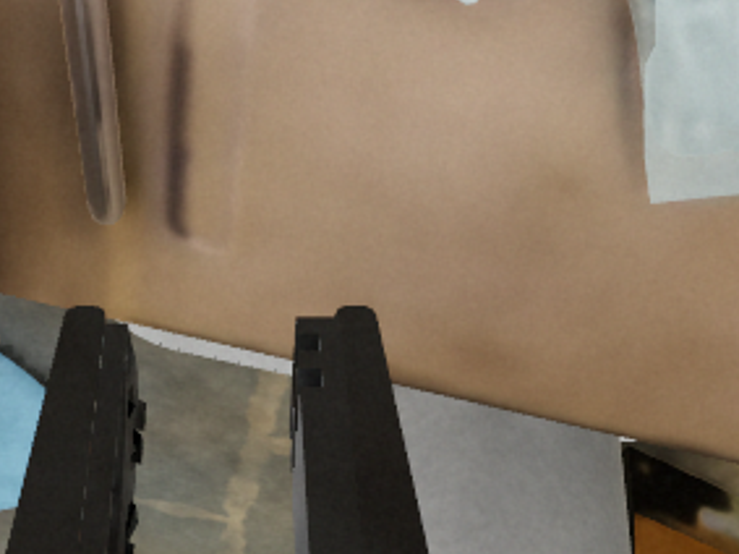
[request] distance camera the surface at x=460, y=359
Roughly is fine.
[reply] 22 cm
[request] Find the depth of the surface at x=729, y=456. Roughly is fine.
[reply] 24 cm
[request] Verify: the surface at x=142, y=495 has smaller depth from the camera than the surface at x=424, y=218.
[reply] no
